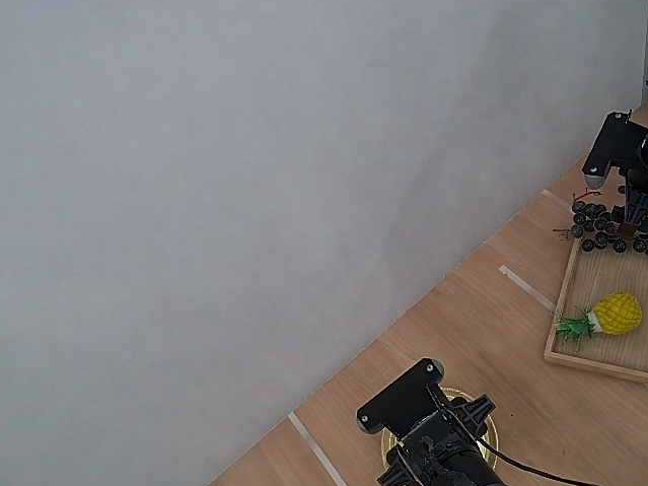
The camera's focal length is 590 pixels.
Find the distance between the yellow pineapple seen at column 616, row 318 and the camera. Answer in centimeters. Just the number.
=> 84.1
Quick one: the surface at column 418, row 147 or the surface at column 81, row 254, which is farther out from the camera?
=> surface at column 418, row 147
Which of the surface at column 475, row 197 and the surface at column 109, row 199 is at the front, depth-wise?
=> surface at column 109, row 199
